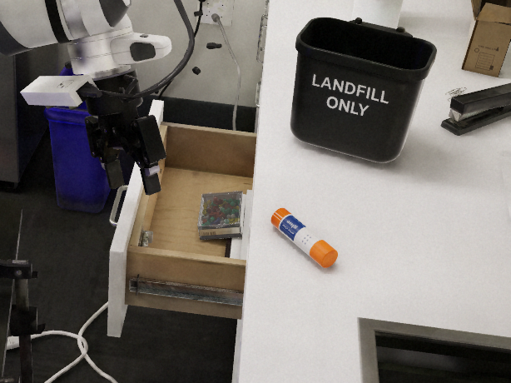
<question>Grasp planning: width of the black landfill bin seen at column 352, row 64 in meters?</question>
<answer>0.18m wide.</answer>
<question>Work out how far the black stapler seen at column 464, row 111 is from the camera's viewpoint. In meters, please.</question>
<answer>1.40m, roughly.</answer>
